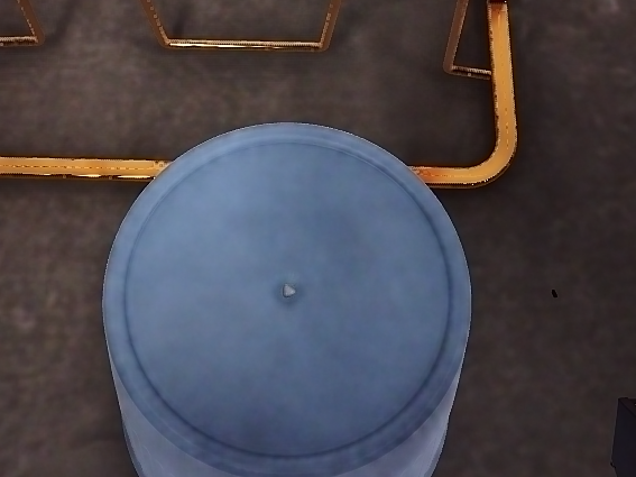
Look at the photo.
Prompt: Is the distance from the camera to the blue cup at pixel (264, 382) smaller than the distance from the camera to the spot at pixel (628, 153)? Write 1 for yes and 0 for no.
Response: 1

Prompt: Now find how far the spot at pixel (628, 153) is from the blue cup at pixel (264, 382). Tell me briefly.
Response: Roughly 168 millimeters in a straight line.

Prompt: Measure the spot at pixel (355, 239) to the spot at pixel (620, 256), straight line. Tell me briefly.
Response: roughly 137 millimeters

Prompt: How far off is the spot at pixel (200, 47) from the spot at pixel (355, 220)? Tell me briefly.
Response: ~134 millimeters

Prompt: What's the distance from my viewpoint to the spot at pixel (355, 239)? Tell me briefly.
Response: It's 149 millimeters away.

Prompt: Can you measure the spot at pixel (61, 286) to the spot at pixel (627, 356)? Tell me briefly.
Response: Somewhere around 152 millimeters.

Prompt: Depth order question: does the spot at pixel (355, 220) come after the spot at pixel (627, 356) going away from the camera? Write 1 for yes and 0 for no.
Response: 0

